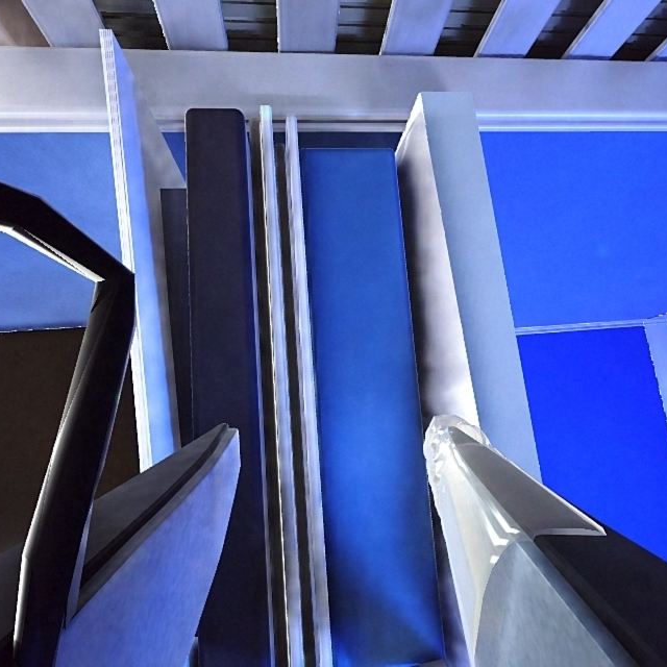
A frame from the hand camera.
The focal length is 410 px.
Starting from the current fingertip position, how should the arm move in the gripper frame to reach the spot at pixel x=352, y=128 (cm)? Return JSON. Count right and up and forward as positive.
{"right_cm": 0.7, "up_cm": 7.5, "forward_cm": 15.1}
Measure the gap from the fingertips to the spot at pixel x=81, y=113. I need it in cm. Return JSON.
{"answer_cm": 18.3}
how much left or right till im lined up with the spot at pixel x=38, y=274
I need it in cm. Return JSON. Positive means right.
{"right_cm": -24.4}
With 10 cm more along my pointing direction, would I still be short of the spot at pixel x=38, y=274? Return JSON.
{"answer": true}
